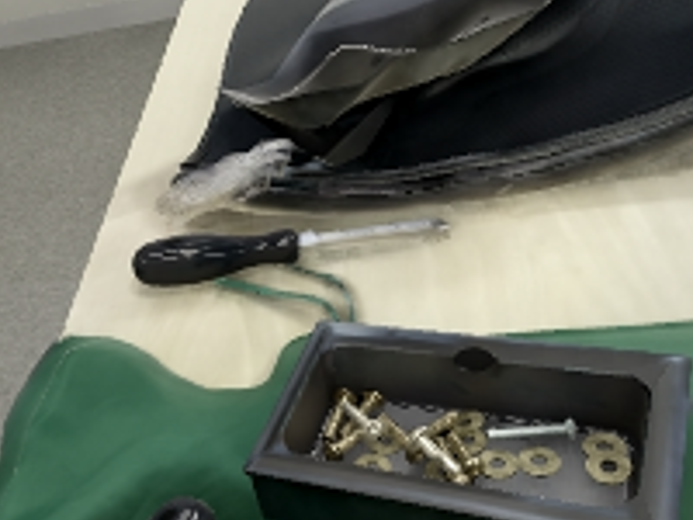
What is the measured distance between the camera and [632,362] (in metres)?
0.460

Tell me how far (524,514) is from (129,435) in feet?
0.699

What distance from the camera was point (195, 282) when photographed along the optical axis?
2.007ft

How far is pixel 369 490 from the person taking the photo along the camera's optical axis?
41.3 cm

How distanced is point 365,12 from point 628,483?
1.125 ft

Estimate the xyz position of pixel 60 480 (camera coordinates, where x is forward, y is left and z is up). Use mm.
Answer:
(481, 151, -117)

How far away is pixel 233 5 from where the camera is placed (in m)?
1.044

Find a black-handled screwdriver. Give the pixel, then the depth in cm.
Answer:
(237, 254), 60.9 cm

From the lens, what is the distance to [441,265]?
23.84 inches

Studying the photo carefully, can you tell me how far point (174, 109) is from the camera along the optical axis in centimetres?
84.8

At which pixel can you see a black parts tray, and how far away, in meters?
(431,383), 0.489 meters

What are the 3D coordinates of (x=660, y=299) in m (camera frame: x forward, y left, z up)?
(0.557, -0.156, -0.023)

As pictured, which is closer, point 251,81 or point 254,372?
point 254,372

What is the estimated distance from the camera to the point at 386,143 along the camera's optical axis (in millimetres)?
683

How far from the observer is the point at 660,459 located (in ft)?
1.352

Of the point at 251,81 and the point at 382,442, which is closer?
the point at 382,442

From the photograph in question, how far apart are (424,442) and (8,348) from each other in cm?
163.3

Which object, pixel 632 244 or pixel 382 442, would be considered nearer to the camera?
pixel 382 442

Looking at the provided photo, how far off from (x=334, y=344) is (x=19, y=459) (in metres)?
0.180
